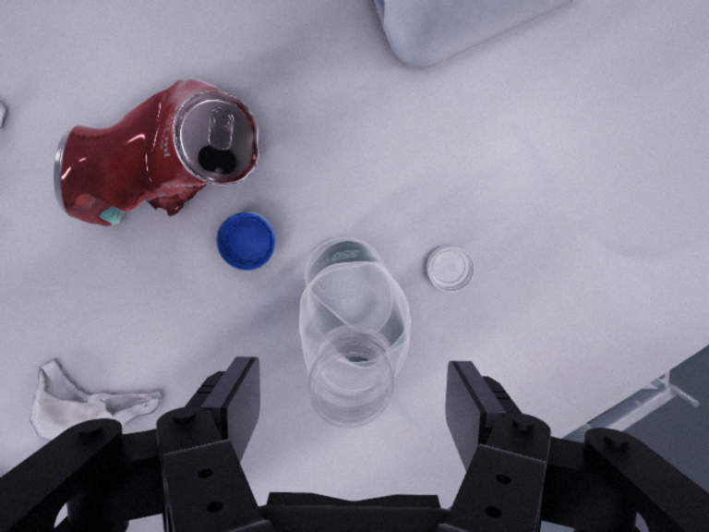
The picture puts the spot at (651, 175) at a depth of 315 millimetres.
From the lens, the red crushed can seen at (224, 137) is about 271 millimetres away.
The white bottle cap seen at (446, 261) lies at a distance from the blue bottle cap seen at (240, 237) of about 147 millimetres.
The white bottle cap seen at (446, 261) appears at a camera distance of 325 millimetres.
